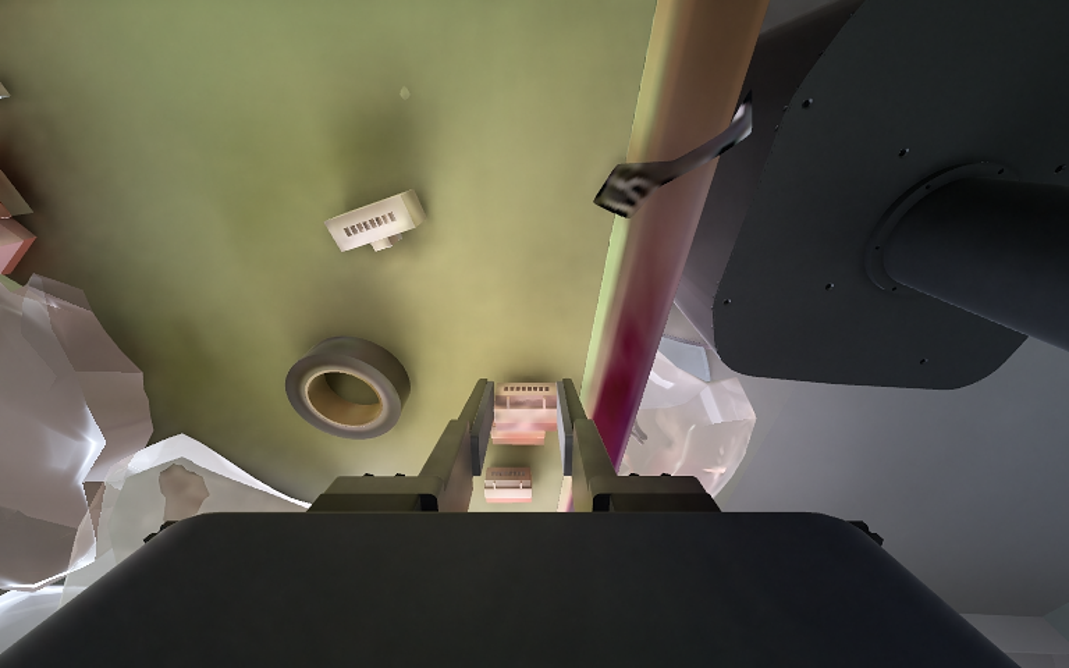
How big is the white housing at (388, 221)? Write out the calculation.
Physical span ~ 3.7 cm
Endpoints: (335, 241), (422, 210)
Apparent span = sqrt((422 - 335)**2 + (241 - 210)**2) = 92 px
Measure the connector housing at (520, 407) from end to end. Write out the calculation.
Physical span ~ 2.9 cm
Endpoints: (494, 407), (556, 407)
Apparent span = 556 - 494 = 62 px
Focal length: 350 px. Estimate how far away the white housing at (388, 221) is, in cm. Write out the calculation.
Depth = focal length * physical span / apparent span = 350 * 3.7 / 92 = 14.1 cm
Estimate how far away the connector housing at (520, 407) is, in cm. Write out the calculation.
Depth = focal length * physical span / apparent span = 350 * 2.9 / 62 = 16.4 cm
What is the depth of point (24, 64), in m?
0.125
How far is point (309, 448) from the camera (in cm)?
22.5
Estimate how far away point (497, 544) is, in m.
0.063
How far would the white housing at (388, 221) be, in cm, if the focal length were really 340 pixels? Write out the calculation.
Depth = focal length * physical span / apparent span = 340 * 3.7 / 92 = 13.7 cm
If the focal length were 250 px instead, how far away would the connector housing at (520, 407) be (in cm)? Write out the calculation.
Depth = focal length * physical span / apparent span = 250 * 2.9 / 62 = 11.7 cm
